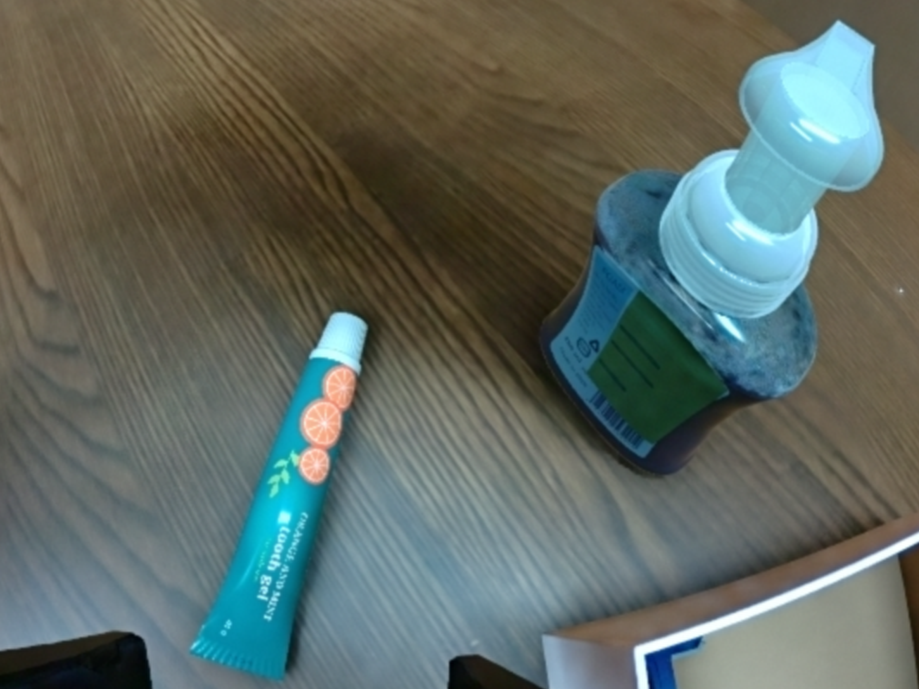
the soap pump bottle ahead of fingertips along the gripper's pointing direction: 10.2 cm
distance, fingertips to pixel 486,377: 18.5 cm
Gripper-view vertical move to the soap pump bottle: up
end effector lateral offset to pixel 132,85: left: 14.6 cm
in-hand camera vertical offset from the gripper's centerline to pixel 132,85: up: 20.2 cm
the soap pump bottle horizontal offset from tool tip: right: 9.3 cm
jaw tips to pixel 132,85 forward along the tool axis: 28.5 cm
